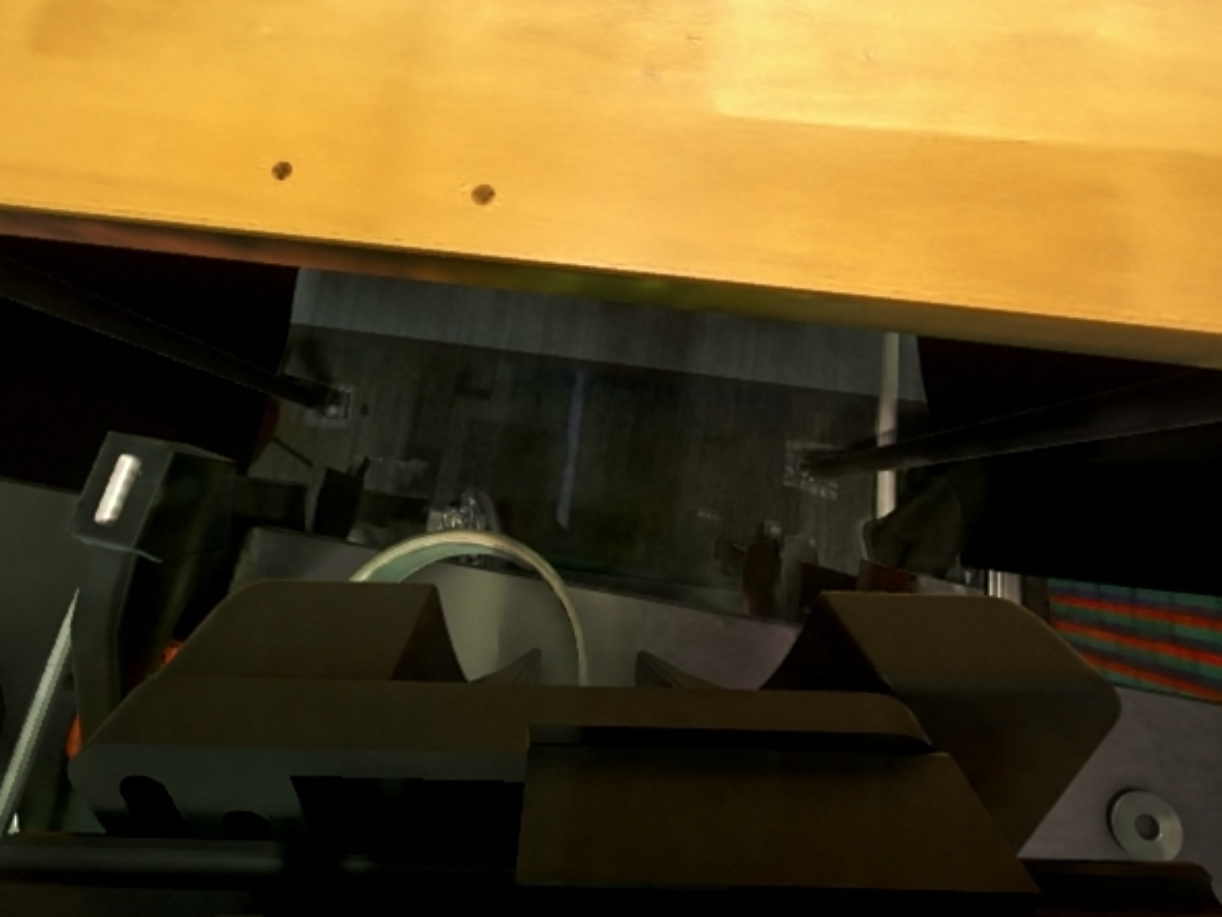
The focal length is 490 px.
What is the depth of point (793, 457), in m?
1.008
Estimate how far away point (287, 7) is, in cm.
20.4
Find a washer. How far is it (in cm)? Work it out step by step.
Position in the image: (1162, 816)
Endpoints: (1106, 823), (1180, 823)
Size in the image = 1180 - 1106 = 74 px
Actual size ≈ 2.1 cm
Depth = focal length * actual size / size in the image = 490 * 2.1 / 74 = 13.9 cm
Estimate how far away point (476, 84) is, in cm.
19.3
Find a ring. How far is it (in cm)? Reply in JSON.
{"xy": [403, 561], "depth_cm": 16.0}
